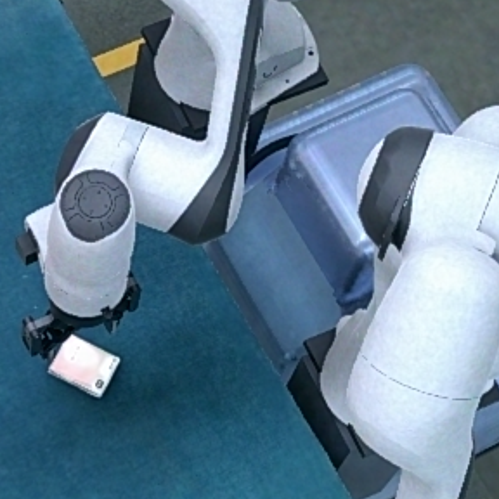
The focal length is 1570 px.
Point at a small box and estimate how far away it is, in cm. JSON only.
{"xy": [84, 373], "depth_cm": 196.8}
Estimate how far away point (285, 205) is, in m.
2.185
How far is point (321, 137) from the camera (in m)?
2.082
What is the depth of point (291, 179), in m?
2.123
